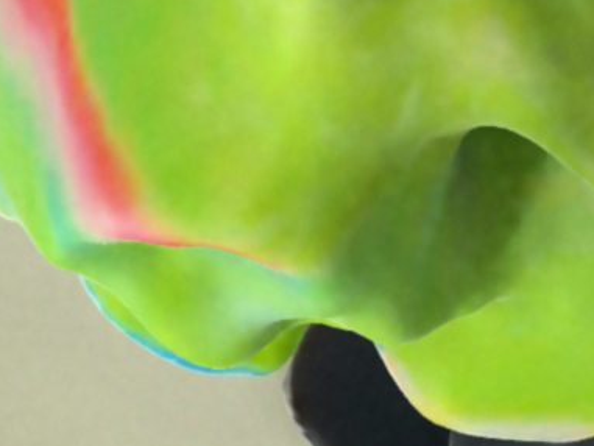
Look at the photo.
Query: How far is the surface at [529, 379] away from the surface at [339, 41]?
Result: 13.9cm.
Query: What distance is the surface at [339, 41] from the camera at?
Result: 19.5cm.
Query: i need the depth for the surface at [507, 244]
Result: 27.6cm.
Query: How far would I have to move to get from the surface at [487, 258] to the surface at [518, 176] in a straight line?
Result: 2.9cm.
